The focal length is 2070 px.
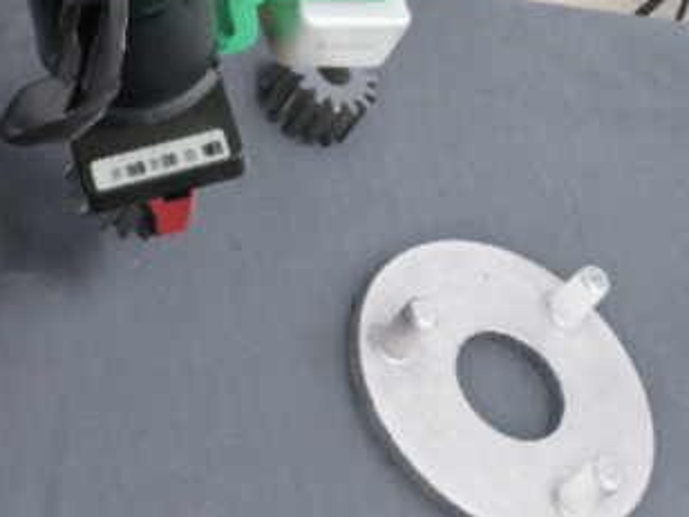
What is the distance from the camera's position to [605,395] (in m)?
0.844

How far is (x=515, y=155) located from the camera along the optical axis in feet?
2.997

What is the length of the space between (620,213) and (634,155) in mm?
41

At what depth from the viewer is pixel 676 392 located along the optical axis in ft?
2.879

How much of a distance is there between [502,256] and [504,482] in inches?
4.39

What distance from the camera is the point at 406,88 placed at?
90.3cm

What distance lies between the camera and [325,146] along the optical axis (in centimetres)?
85.6

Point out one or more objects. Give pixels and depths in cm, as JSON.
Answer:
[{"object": "silver carrier", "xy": [441, 280], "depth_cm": 83.5}]

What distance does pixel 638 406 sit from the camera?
850 mm

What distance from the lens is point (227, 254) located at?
798mm

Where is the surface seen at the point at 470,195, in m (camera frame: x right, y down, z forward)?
(0.054, -0.027, 0.884)

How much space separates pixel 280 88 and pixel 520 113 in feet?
0.452

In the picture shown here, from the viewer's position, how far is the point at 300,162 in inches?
33.29

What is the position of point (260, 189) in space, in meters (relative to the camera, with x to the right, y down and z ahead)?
(-0.033, -0.028, 0.826)
